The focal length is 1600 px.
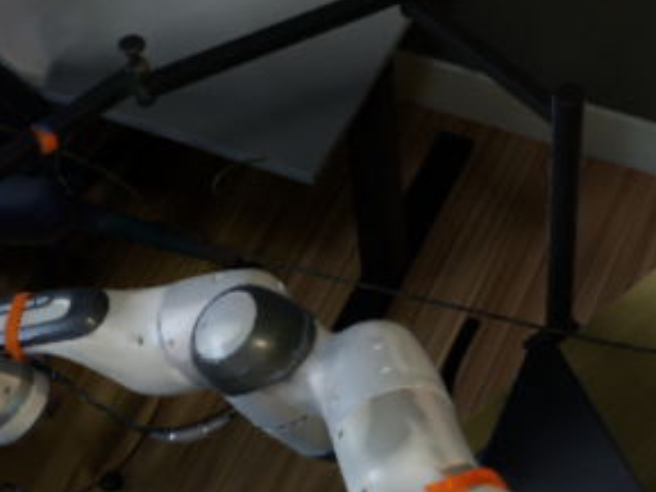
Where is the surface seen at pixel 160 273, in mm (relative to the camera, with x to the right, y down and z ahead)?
(-301, 49, 2921)

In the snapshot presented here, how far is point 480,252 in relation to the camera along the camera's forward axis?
2.886 metres

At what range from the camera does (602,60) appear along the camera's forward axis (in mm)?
2802

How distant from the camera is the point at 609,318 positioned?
6.148 feet

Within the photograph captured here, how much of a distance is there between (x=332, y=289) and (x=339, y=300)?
0.092 ft

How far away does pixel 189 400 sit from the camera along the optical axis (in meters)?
2.755

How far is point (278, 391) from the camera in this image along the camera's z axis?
145.3 centimetres

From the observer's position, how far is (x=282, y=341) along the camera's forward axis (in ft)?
4.694

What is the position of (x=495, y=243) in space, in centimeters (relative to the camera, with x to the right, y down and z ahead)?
(30.4, -0.4, 289.5)

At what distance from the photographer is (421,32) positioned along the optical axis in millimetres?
2965

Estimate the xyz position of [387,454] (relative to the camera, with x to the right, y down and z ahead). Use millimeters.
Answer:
(49, 173, 1332)

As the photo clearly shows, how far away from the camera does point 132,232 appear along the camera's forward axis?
9.328 ft

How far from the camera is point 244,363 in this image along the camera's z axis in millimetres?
1429
